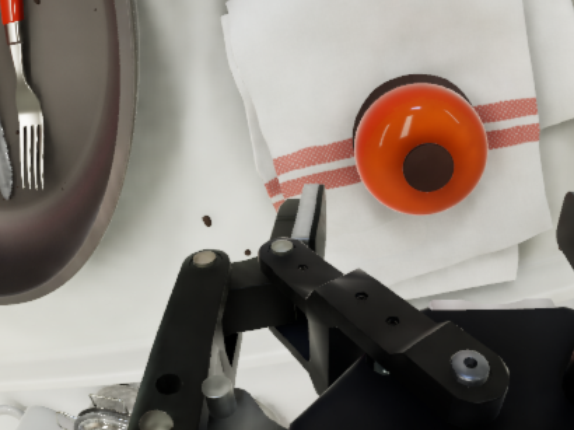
Operator: In this photo, does the red handled cutlery near <14, 32> lie less than 20 inches from the point the shot was taken from? Yes or no?
Robot: yes
Operator: Please tell me whether the surface at <81, 418> or the red handled knife near <0, 150> is farther from the camera.
Robot: surface at <81, 418>
Operator: At what distance from the camera does the surface at <109, 72> appear? Answer in inches.
Robot: 9.4
Operator: Check which of the surface at <205, 398> and the surface at <42, 101> is farther from the camera.
Robot: surface at <42, 101>
